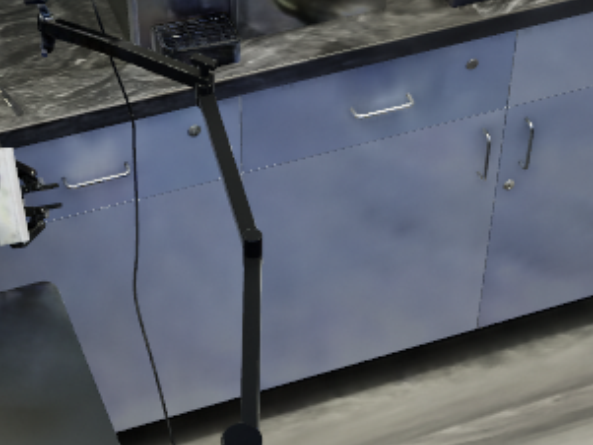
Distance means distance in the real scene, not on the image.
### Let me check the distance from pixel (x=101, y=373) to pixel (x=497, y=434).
0.79 m

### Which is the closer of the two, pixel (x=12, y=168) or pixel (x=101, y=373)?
pixel (x=12, y=168)

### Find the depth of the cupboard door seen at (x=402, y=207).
2.78 m

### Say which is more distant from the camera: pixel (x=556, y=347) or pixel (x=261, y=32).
pixel (x=556, y=347)

